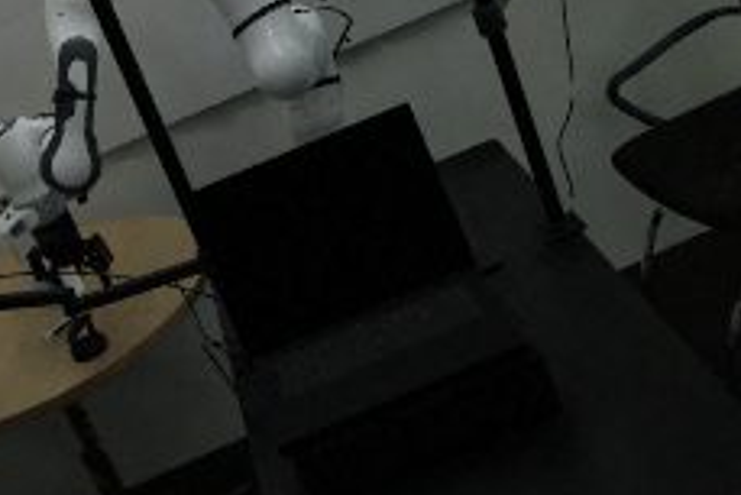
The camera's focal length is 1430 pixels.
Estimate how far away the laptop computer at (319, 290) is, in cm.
205.6
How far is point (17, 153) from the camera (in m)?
2.39
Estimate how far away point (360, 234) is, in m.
2.06
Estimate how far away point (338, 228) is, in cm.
206.2
